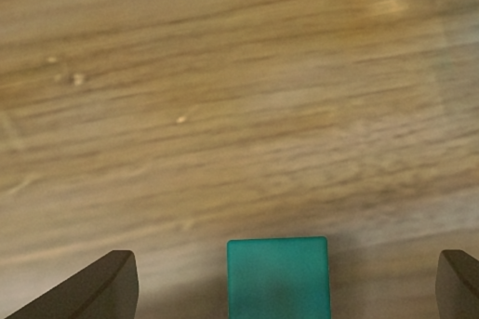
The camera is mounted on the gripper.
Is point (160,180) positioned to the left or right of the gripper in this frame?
left
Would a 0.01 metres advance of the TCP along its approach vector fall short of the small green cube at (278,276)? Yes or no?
yes
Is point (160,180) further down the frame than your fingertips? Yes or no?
no
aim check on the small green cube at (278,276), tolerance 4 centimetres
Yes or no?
yes
